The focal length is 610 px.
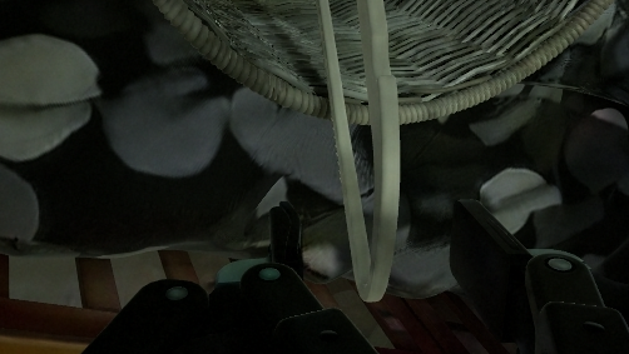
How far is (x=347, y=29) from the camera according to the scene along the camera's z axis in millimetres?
348

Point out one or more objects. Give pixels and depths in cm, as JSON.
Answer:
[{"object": "white hanger", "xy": [387, 160], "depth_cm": 15.2}]

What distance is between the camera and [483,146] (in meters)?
0.671

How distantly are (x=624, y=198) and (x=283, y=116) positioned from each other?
49.9cm

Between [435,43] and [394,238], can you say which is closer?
[394,238]

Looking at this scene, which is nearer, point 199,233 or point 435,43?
point 435,43

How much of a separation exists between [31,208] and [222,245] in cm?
19.2

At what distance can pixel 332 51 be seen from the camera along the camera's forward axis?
0.256 metres

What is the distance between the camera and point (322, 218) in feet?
2.205

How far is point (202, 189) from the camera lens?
1.693 feet

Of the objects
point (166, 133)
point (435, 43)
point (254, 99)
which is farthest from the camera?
point (254, 99)

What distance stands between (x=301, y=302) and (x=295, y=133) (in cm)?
44.1

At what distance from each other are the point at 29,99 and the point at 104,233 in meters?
0.136

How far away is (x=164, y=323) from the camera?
0.105 meters

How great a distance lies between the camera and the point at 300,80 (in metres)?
0.255

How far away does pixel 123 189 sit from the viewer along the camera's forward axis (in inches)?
19.37

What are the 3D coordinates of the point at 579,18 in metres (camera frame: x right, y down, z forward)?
(0.122, -0.074, 0.292)

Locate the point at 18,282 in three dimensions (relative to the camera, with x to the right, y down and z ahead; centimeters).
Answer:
(-73.6, 26.1, 146.4)
